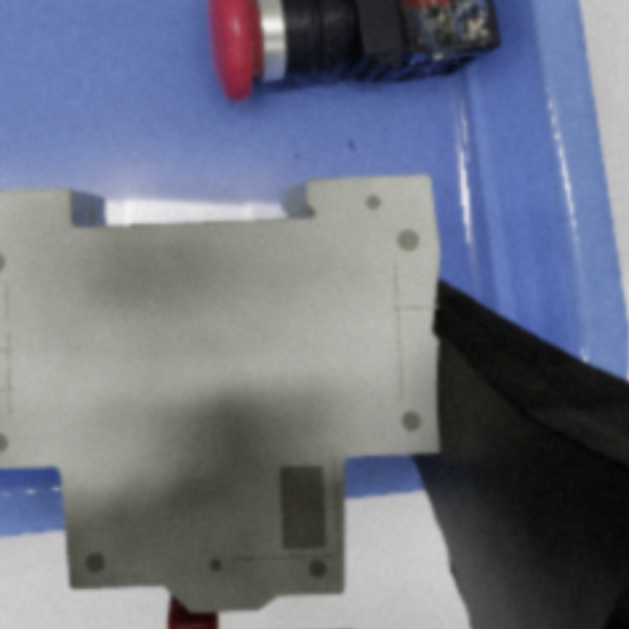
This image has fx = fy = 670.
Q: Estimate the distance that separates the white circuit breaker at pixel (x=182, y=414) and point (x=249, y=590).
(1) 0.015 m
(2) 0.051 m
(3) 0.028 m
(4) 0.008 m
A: (3) 0.028 m
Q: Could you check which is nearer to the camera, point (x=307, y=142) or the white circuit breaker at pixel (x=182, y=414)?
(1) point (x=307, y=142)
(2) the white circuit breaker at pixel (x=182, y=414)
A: (2) the white circuit breaker at pixel (x=182, y=414)
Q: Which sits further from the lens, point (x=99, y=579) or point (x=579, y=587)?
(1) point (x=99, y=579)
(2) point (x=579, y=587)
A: (1) point (x=99, y=579)
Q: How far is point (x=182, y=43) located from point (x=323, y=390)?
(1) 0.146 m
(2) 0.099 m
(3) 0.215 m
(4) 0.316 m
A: (1) 0.146 m
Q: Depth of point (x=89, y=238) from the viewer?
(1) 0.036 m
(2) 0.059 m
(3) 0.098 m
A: (3) 0.098 m
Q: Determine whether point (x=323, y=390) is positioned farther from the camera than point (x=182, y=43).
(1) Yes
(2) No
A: (2) No
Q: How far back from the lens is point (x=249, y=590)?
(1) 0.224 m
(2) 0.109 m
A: (2) 0.109 m
